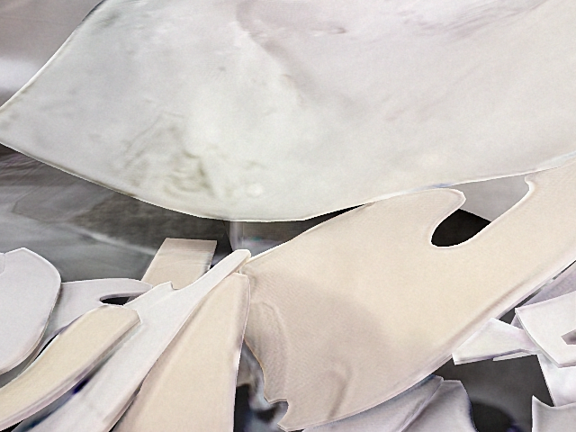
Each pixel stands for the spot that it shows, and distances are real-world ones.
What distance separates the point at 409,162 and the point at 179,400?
0.382 ft

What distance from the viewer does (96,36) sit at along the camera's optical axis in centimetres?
26.9

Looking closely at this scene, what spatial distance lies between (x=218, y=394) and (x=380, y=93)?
14.1cm

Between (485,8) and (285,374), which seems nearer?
(285,374)

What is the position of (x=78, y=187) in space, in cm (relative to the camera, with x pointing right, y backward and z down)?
(-10.8, -33.6, -1.5)

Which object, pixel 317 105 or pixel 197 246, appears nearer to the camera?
pixel 317 105

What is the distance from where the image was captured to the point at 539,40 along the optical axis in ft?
0.718

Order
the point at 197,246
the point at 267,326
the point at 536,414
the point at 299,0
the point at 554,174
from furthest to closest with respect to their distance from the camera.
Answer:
the point at 299,0
the point at 197,246
the point at 267,326
the point at 554,174
the point at 536,414

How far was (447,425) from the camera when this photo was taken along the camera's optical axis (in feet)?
0.563

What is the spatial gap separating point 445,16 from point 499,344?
152mm

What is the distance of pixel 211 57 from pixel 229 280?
0.123 metres

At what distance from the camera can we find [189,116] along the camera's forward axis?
0.256 meters

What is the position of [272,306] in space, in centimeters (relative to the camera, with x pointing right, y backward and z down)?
(-0.5, -22.6, 3.1)

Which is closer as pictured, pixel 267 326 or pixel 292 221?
pixel 267 326

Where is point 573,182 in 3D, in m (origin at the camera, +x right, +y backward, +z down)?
(0.079, -0.185, -0.009)

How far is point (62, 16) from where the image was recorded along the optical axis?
35.6 centimetres

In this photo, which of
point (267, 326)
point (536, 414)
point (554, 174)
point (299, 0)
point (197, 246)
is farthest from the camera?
point (299, 0)

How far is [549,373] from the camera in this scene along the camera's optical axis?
0.182m

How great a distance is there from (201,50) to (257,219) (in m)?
0.082

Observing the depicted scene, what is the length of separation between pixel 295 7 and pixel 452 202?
144 millimetres

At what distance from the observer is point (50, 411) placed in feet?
0.534

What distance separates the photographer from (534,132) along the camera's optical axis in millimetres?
204

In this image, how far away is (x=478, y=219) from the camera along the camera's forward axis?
279 millimetres
